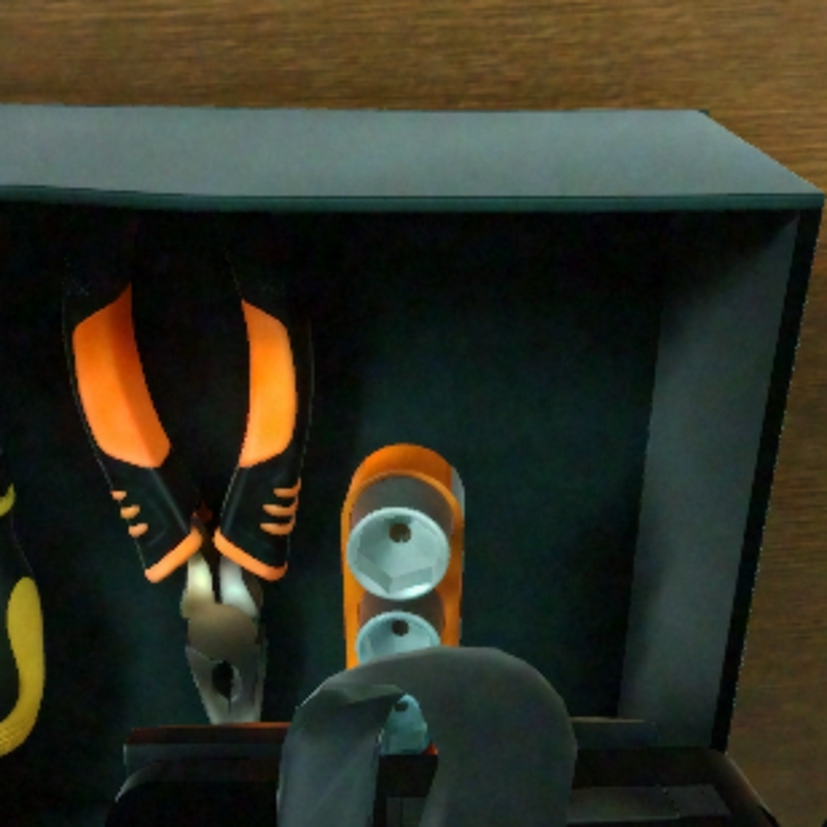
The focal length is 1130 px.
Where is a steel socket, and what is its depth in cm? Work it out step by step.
Location: (401, 527)
Edges: (398, 475), (398, 598)
Apparent span = 598 - 475 = 123 px
Actual span: about 1.9 cm
Distance from the camera = focal length * actual span / apparent span = 1130 * 1.9 / 123 = 17.5 cm
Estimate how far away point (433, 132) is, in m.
0.204
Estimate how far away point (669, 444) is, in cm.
23.5
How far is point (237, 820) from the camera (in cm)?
12.1
